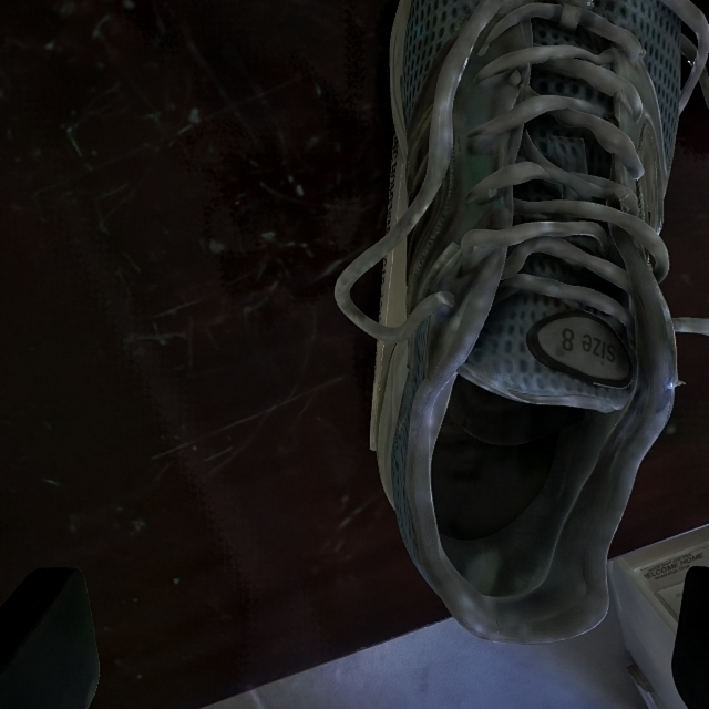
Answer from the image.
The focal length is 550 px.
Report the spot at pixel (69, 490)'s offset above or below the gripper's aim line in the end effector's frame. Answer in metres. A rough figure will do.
0.06 m down
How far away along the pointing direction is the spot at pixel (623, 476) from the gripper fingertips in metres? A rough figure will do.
approximately 0.07 m
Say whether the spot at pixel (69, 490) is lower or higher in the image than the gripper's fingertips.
higher
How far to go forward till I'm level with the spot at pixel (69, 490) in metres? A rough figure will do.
approximately 0.15 m
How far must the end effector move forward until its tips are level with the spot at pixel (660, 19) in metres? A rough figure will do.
approximately 0.10 m
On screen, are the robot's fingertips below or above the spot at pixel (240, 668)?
above
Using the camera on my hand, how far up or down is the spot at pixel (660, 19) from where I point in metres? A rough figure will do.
0.12 m up
